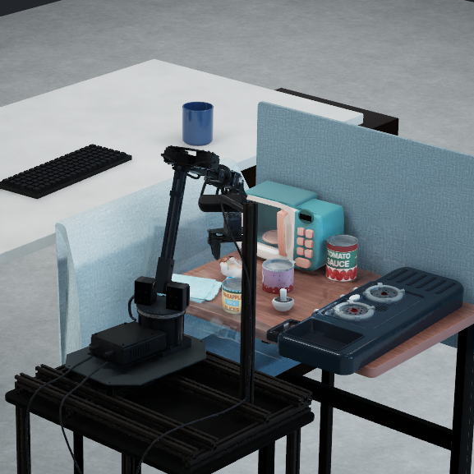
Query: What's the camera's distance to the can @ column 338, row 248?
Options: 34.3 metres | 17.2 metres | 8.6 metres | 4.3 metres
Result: 4.3 metres
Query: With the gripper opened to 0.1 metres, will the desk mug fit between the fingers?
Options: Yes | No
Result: Yes
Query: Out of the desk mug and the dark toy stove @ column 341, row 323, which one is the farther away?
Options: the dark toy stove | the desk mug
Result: the desk mug
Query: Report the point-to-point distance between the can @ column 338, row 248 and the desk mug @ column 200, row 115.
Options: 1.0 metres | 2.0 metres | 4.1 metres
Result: 1.0 metres
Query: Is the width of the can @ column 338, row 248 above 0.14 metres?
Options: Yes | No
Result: No
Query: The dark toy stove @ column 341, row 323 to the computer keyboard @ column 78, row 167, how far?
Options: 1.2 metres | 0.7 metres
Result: 1.2 metres
